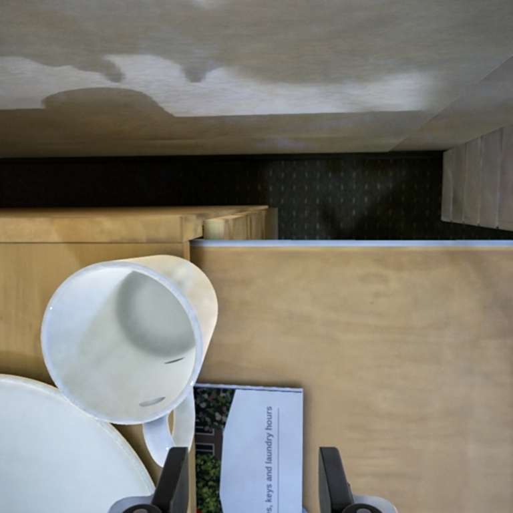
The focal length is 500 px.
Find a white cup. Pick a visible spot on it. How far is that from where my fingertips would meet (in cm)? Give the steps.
Where the fingertips would meet: pixel (253, 469), depth ≈ 18.4 cm
White cup: pixel (133, 316), depth ≈ 37.1 cm
Ahead = object depth - fingertip depth = 37.1 - 18.4 = 18.7 cm
Right of the fingertips ≈ -9.0 cm
Down from the fingertips ≈ -3.3 cm
Straight-line distance = √(ahead² + right² + down²) = √(18.7² + (-9.0)² + (-3.3)²) = 21.0 cm
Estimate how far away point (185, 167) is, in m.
1.105
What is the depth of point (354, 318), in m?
0.394
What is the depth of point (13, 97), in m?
0.437
